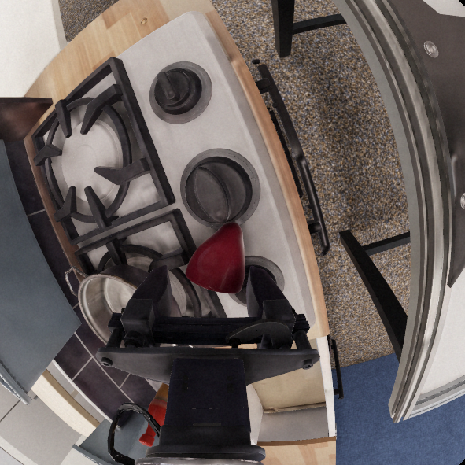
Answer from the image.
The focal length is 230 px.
Query: How far to go forward till I'm level with the stove knob at (216, 189) in inches?
Result: The fingertips would come level with the stove knob at (216, 189) after a forward move of 0.8 in.
Query: Give the fingertip-relative position of the surface at (181, 140), gripper frame. Use inches.
Result: The arm brings its fingertips to the surface at (181, 140) by translating the gripper 0.8 in to the left, 3.2 in up and 2.0 in forward.
Query: In the left-right direction, how far is the surface at (115, 145) from the fingers in inches?
Result: The left/right gap between the gripper fingers and the surface at (115, 145) measures 3.0 in to the left.
Query: what's the forward distance to the black door handle at (310, 189) from the fingertips along the gripper's pointing direction
Use inches.
Result: The forward distance from the fingertips along the gripper's axis to the black door handle at (310, 189) is 3.3 in.
Query: Lateral shift needed to align the end effector with the black door handle at (310, 189) in inches?
Result: The side offset from the fingertips to the black door handle at (310, 189) works out to 3.7 in to the right.
Query: Does the surface at (226, 119) lie left or right of the jaws?
Result: Horizontally, the surface at (226, 119) is offset from the gripper to the right.
